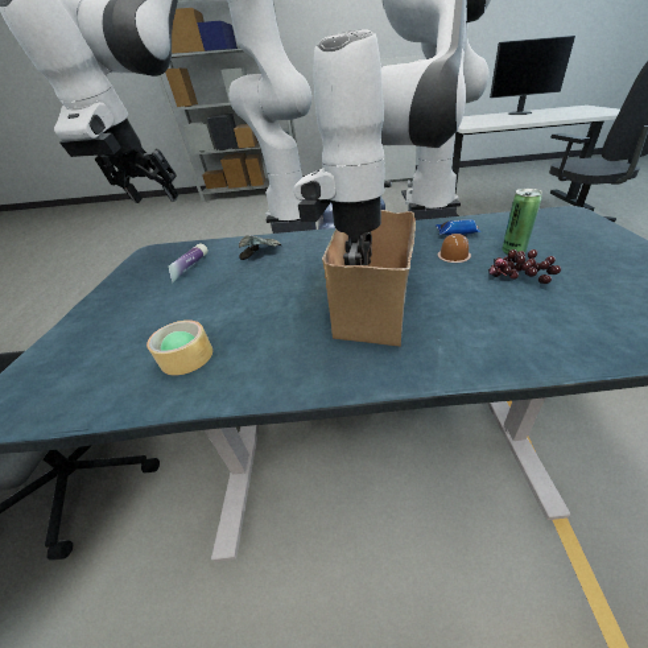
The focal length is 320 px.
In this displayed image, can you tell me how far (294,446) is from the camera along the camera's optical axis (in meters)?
1.268

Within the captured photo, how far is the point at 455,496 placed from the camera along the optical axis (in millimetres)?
1012

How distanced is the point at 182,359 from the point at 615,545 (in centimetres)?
127.1

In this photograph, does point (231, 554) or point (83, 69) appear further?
point (231, 554)

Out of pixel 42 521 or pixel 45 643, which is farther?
pixel 42 521

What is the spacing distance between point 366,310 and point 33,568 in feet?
4.476

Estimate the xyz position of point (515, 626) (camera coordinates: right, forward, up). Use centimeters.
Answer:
(50.0, 74.0, -78.1)

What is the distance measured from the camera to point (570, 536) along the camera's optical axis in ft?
2.830

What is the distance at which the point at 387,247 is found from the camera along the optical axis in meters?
0.687

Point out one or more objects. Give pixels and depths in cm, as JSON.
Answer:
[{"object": "yellow tape roll", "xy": [188, 363], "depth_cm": 56.8}, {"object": "brown jelly cup", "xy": [453, 243], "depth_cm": 75.5}, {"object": "dark red grapes", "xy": [532, 267], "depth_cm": 65.0}, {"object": "green can", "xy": [518, 225], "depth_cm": 71.1}]

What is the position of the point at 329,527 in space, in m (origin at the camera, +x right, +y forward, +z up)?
(0.029, 1.011, -0.661)

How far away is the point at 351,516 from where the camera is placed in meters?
1.023

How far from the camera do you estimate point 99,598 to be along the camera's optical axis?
97.4 centimetres

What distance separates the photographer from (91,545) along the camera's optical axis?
3.609ft

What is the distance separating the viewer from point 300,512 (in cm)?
106.3

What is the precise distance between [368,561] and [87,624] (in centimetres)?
79.4

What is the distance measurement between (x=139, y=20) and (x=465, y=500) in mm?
1384

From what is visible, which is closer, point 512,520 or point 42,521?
point 512,520
